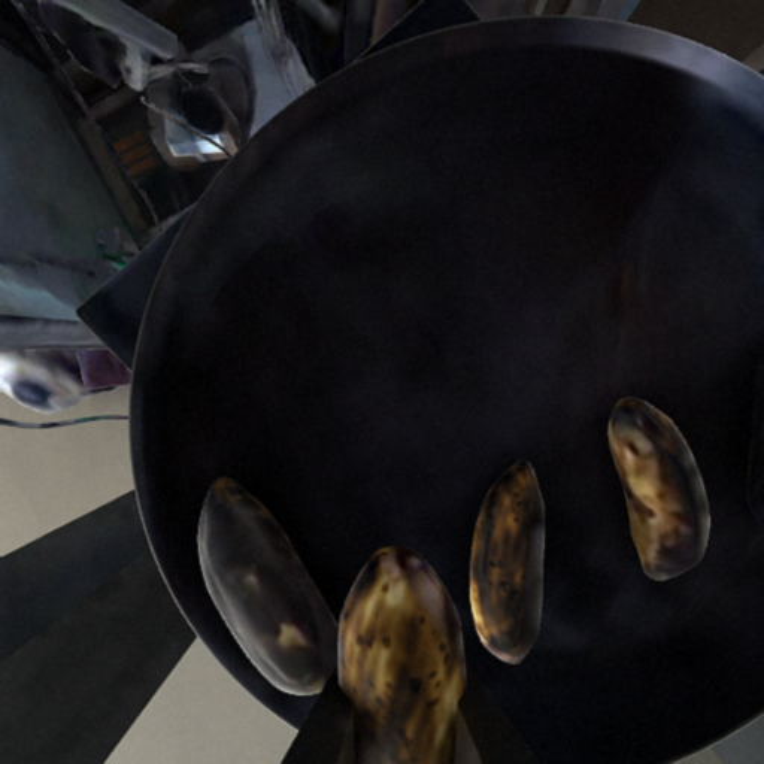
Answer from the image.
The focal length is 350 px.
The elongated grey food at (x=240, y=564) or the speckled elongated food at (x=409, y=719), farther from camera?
The elongated grey food
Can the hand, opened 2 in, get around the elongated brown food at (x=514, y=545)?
Yes
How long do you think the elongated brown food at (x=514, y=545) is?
3.0 in
